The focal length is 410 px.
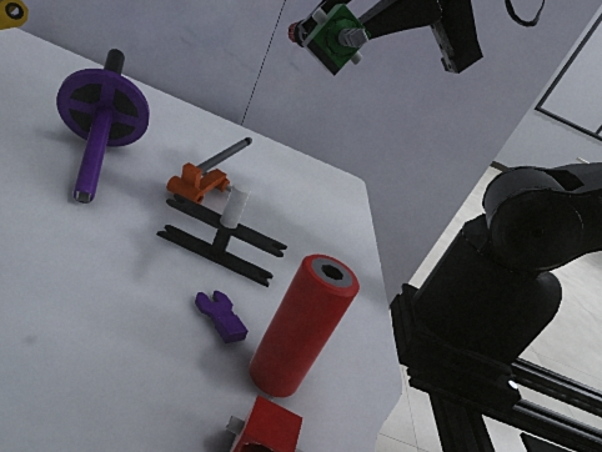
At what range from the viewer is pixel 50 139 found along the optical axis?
1.119 feet

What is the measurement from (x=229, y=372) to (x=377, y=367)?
0.10m

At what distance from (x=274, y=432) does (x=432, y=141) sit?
59.7 cm

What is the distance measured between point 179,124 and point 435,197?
1.479 ft

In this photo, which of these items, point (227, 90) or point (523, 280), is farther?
point (227, 90)

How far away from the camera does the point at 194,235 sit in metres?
0.31

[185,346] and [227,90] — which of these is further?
[227,90]

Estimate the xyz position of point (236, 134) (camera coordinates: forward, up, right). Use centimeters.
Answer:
(54.9, 12.2, -8.7)

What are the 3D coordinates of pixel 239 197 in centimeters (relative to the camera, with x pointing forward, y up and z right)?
(26.8, 1.8, -4.1)

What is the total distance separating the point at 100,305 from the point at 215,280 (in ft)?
0.25

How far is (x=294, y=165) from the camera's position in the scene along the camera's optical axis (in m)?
0.54

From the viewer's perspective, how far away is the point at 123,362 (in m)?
0.19

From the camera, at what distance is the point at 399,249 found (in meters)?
0.77

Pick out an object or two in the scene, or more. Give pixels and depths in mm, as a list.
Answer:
- wheel (104, 96): 332 mm
- purple forked connector (215, 310): 242 mm
- orange mechanical component (215, 179): 371 mm
- roller (320, 296): 182 mm

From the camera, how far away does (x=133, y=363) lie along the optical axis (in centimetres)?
19.6

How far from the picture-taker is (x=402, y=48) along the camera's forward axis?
602mm

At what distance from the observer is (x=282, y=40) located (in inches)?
23.16

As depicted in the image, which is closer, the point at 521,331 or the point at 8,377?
the point at 8,377
